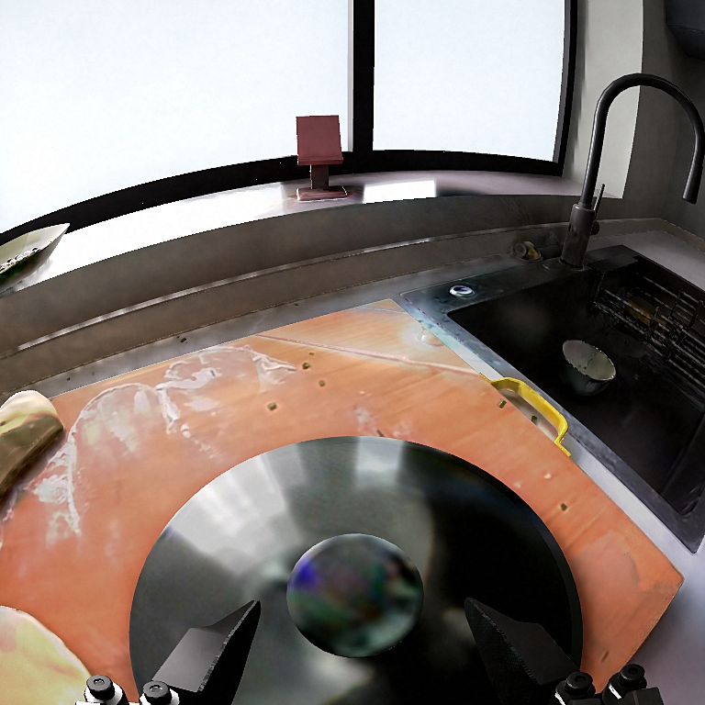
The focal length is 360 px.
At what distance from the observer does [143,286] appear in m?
0.36

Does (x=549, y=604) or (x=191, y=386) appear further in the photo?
(x=191, y=386)

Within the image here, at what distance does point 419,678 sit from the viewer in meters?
0.10

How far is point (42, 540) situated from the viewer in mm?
164

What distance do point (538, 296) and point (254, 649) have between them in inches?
22.96

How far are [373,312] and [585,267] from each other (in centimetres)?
48.4

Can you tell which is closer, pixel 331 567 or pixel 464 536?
pixel 331 567

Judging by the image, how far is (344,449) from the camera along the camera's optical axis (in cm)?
22.9

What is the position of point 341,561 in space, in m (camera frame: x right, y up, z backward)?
(-0.004, -0.078, -0.120)

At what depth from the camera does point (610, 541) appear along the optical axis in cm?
17.4

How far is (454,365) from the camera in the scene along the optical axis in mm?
322

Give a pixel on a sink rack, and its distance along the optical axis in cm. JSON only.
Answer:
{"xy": [617, 264], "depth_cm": 61.1}

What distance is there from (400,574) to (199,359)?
0.28 m

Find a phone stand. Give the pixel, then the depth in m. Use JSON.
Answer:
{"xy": [314, 142], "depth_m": 0.463}

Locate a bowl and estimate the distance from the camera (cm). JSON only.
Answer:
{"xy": [583, 375], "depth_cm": 54.1}

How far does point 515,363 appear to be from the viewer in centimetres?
61.1

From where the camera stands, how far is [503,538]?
0.17m

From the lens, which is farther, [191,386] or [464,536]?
[191,386]

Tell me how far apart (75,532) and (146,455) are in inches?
3.25

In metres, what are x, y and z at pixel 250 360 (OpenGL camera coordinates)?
(-0.095, -0.007, -0.327)
